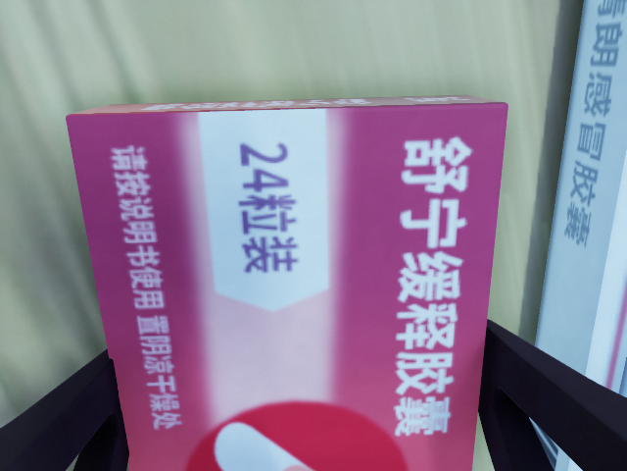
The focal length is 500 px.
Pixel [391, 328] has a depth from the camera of 9.9 cm.
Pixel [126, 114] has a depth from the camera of 8.5 cm.
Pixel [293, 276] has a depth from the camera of 9.5 cm.
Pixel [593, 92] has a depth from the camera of 9.8 cm.
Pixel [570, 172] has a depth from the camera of 10.7 cm.
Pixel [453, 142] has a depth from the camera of 8.8 cm.
